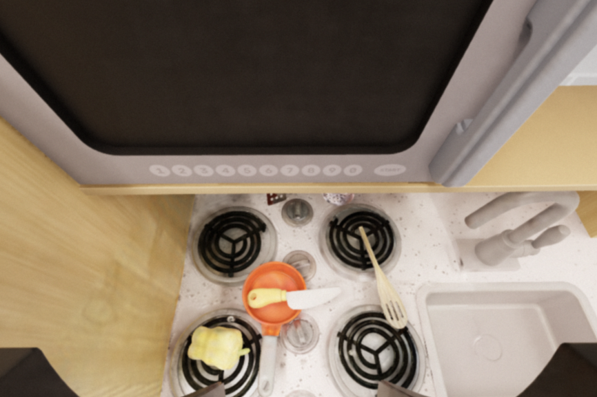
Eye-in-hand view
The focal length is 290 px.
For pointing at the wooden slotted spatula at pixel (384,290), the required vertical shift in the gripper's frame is down.
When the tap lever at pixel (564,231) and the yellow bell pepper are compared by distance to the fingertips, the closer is the yellow bell pepper.
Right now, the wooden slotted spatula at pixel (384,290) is 30 centimetres from the gripper tips.
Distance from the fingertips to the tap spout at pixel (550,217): 36 centimetres.
